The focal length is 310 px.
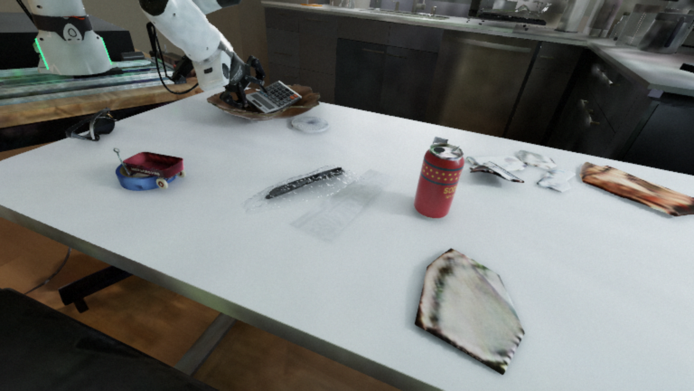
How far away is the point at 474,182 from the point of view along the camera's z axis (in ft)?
2.18

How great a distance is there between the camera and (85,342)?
531 millimetres

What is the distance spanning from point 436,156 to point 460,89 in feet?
6.81

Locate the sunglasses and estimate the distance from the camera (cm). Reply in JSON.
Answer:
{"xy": [107, 121], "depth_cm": 73.3}

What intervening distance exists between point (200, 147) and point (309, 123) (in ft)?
0.94

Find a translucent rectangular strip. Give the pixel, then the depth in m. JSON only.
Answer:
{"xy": [361, 194], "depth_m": 0.589}

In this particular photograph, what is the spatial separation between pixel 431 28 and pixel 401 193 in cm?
205.3

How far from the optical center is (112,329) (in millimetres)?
1085

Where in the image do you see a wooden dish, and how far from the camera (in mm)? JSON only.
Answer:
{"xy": [294, 111], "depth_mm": 849}

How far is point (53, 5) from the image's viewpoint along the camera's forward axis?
0.77m

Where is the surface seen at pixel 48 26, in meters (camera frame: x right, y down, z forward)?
(-0.762, -0.430, 0.781)

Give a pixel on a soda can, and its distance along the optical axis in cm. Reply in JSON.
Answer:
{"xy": [434, 176], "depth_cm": 49.7}

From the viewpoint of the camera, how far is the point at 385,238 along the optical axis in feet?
1.62

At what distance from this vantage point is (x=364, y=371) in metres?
0.35

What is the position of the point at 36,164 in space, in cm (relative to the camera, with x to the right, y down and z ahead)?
(-60.2, -6.0, 59.4)

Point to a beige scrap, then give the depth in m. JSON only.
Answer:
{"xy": [468, 308], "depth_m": 0.383}

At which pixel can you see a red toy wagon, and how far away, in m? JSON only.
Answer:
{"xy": [145, 162], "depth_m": 0.584}

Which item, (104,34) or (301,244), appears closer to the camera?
(301,244)

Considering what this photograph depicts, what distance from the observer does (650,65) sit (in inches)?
47.54

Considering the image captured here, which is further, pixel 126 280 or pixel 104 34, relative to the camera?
pixel 126 280

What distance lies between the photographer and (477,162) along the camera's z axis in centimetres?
72.7

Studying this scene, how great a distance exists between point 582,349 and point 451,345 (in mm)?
157
